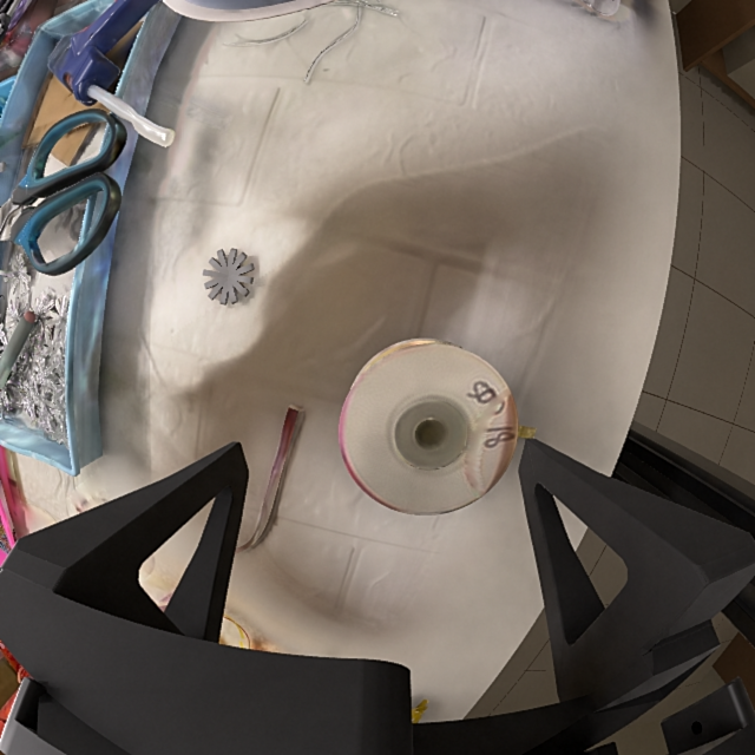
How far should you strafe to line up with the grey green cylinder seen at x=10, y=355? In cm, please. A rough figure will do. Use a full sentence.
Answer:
The lateral move that lines the hand up with the grey green cylinder seen at x=10, y=355 is 24 cm left.
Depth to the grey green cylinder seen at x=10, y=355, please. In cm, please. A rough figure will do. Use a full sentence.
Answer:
The grey green cylinder seen at x=10, y=355 sits 17 cm from the camera.
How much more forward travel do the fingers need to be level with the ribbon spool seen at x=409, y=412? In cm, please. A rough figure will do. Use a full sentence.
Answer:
Moving straight along its axis, the tool tip reaches the level of the ribbon spool seen at x=409, y=412 after 3 cm.
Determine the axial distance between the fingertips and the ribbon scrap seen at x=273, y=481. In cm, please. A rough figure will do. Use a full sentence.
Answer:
Measured along the approach axis, the fingertips are short of the ribbon scrap seen at x=273, y=481 by 6 cm.
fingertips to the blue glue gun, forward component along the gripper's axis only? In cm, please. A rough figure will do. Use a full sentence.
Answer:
Along the gripper's pointing direction, the blue glue gun lies ahead of the fingertips by 10 cm.
